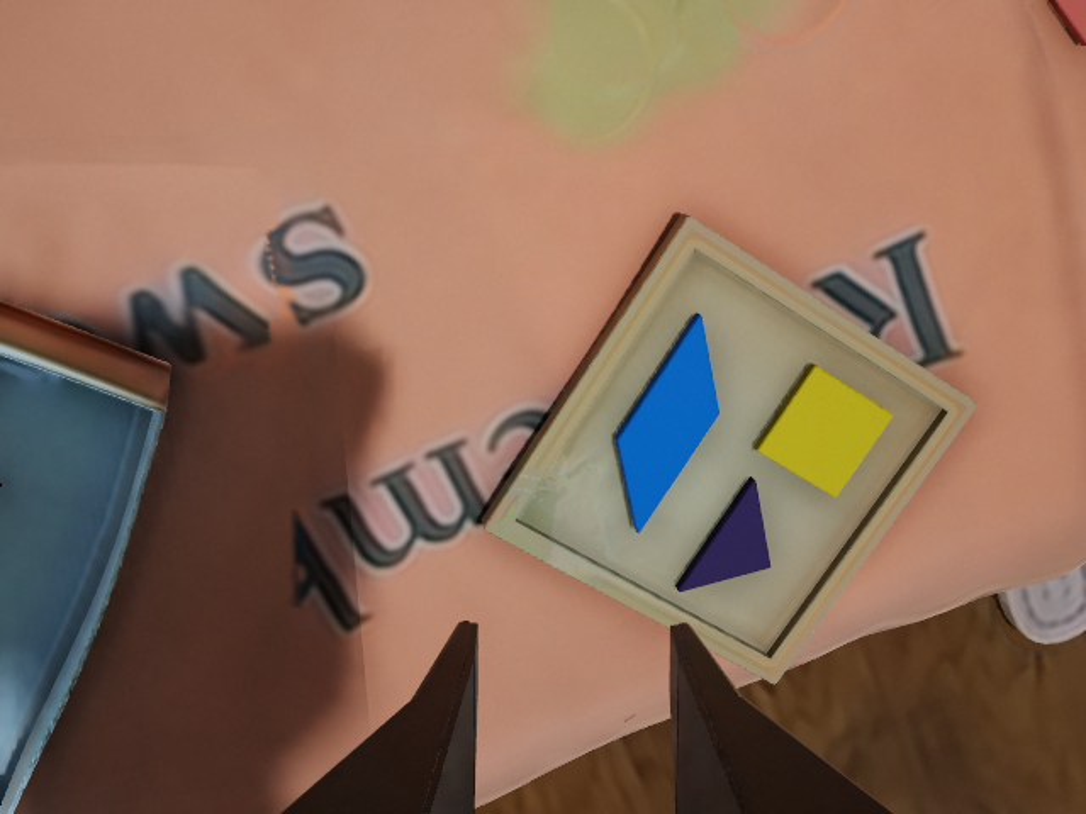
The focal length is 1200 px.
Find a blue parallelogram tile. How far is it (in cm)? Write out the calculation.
Position in the image: (654, 418)
Edge pixels: (636, 402), (698, 443)
Size in pixels = sqrt((698 - 636)^2 + (443 - 402)^2) = 74 px
Physical size ≈ 2.2 cm
Distance from the camera = focal length * physical size / size in pixels = 1200 * 2.2 / 74 = 35.7 cm
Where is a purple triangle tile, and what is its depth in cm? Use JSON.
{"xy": [715, 560], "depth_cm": 35.6}
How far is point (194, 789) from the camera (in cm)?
36.3
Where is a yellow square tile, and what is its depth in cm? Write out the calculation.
Position in the image: (818, 424)
Edge pixels: (794, 474), (852, 388)
Size in pixels = sqrt((852 - 794)^2 + (474 - 388)^2) = 104 px
Physical size ≈ 3.0 cm
Distance from the camera = focal length * physical size / size in pixels = 1200 * 3.0 / 104 = 34.6 cm
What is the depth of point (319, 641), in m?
0.354
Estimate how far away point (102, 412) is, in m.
0.324
